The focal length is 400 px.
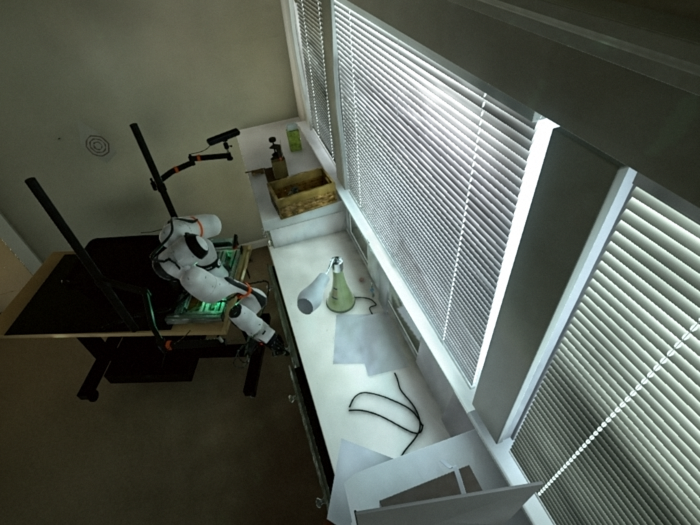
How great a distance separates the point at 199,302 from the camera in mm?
2051

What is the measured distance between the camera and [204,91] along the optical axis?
8.640 feet

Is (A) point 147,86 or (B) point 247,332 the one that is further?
(A) point 147,86

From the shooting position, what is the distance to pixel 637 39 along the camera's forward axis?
0.420m

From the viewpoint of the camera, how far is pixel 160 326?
6.413ft

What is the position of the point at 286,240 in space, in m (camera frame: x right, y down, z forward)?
(-0.348, -0.117, 2.201)

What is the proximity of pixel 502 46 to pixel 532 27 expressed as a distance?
85 millimetres

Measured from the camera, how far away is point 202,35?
243.5 centimetres

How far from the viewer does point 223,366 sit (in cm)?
269.5

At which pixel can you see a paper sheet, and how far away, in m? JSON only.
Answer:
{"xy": [381, 359], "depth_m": 1.655}

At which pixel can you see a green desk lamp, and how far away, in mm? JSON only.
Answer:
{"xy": [314, 292], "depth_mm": 1485}

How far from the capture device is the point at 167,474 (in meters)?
2.217

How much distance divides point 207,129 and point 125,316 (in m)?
1.498

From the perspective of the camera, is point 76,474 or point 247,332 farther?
point 76,474

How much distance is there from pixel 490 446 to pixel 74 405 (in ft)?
8.548

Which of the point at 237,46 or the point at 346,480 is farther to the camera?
the point at 237,46

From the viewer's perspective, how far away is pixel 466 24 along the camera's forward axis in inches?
29.56

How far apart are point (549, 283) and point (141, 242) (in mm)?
1989

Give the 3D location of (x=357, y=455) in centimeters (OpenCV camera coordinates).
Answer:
(2.3, 56.4, 118.1)

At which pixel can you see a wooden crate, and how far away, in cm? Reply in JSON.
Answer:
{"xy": [323, 193], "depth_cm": 204.9}
